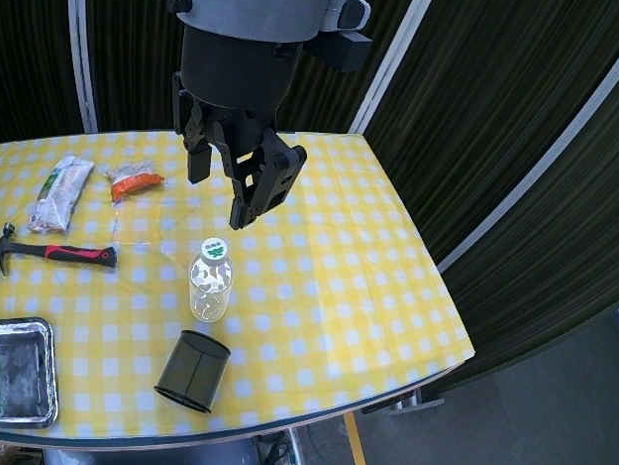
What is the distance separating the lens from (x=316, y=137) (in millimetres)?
900

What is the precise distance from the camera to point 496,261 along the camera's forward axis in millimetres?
1073

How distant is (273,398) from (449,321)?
41.3 cm

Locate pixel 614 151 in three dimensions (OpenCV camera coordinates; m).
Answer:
(0.873, -0.231, 0.607)

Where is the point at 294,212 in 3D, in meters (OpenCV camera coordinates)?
(-0.033, -0.043, 0.705)

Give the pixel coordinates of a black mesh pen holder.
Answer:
(182, 381)

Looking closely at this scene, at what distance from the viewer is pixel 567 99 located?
729 millimetres

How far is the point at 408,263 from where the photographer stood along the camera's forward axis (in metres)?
0.714

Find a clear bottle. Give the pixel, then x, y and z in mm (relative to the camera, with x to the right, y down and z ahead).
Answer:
(213, 290), at (-119, 71, 384)

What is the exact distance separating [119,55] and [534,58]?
1266 mm

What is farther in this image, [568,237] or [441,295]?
[568,237]

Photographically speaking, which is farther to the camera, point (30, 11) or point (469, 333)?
point (469, 333)

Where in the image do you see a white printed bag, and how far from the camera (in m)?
(51,203), 0.497 m

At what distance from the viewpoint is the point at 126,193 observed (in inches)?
23.75

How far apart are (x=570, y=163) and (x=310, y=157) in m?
0.846

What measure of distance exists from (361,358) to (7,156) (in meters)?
0.959

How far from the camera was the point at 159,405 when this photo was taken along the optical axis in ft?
1.320

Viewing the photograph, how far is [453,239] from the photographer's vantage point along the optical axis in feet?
4.280

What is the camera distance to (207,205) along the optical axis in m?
0.648

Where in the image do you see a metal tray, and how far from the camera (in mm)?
(21, 353), 353 mm

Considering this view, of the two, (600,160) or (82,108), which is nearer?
(600,160)
